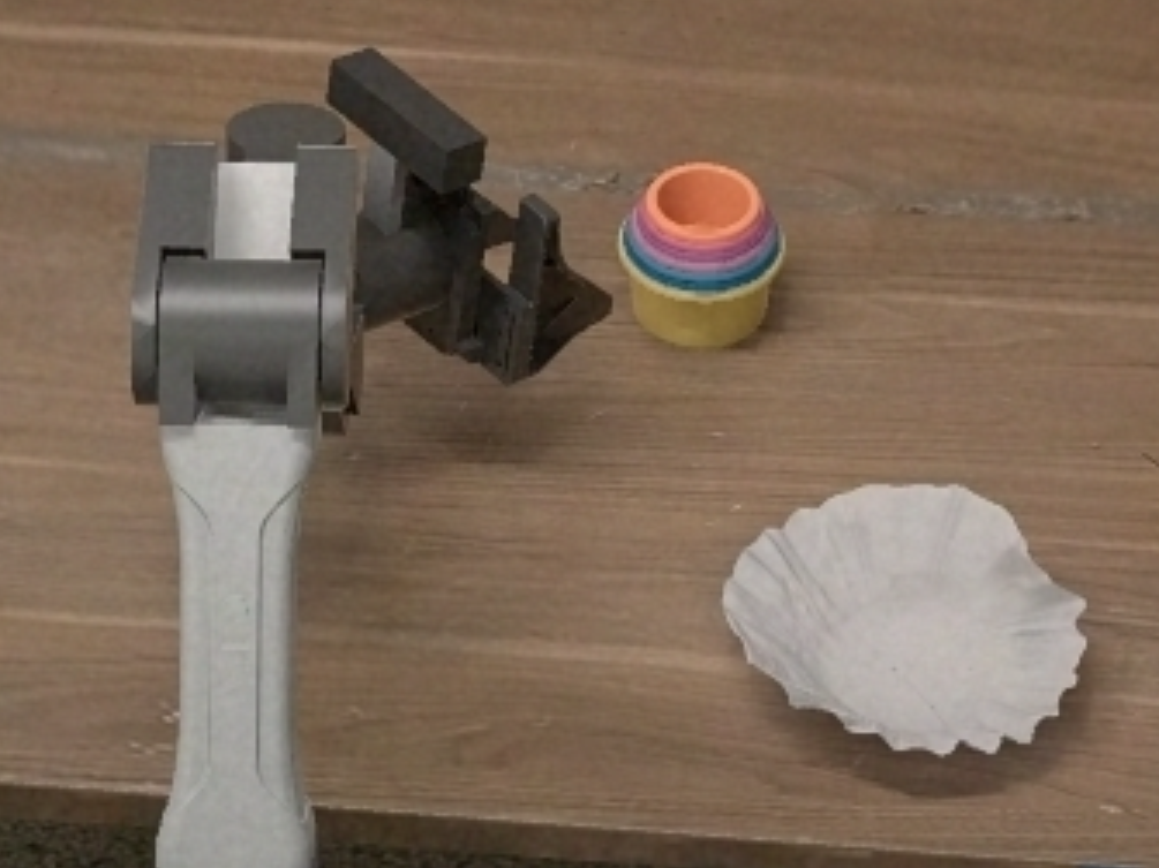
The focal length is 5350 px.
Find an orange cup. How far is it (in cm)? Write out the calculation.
Pixel: (710, 209)
Opposite edges: (646, 202), (761, 202)
Apparent span = 761 − 646 = 115 px
Real span ≈ 5.9 cm
Distance = focal length × real span / apparent span = 5350 × 5.9 / 115 = 274.5 cm
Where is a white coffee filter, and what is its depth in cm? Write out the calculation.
Pixel: (845, 582)
Opposite edges: (727, 619), (1075, 619)
Apparent span = 1075 − 727 = 348 px
Real span ≈ 16.8 cm
Distance = focal length × real span / apparent span = 5350 × 16.8 / 348 = 258.3 cm
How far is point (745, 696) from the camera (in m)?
2.585
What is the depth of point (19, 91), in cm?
291.1
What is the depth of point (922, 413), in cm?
274.5
